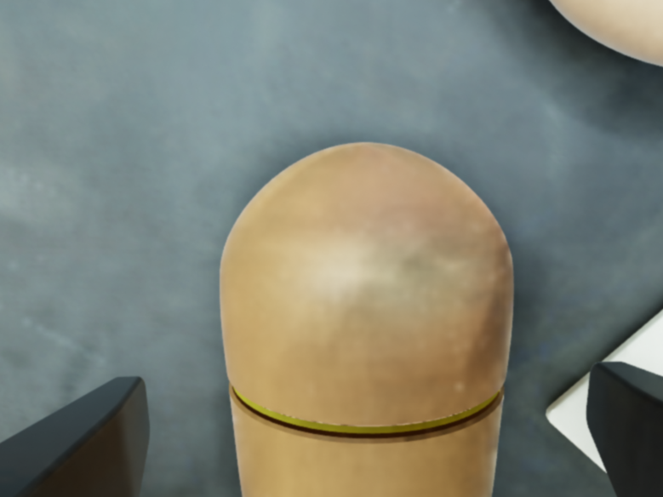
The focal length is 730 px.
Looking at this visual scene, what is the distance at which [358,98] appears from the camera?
4.89 inches

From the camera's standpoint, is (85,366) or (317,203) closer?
(317,203)

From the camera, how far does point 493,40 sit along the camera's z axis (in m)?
0.12

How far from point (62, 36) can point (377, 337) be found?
0.07 metres

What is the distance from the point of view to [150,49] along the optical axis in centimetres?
12.0

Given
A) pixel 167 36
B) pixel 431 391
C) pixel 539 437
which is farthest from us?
pixel 539 437

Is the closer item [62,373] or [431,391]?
[431,391]

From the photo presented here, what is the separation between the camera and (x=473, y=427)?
3.96 inches

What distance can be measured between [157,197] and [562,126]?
0.07 meters

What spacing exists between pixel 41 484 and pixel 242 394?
0.118 ft

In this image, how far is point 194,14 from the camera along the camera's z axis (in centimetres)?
11.9

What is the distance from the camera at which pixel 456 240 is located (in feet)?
0.31

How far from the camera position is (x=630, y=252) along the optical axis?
13.5cm

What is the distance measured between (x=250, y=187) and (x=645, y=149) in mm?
69

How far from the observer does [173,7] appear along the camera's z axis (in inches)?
4.65

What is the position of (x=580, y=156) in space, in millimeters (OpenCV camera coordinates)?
(43, -16, 129)

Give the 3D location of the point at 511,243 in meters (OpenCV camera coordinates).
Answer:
(0.032, -0.001, 0.134)

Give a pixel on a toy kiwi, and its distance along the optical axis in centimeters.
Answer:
(420,271), 9.0 centimeters
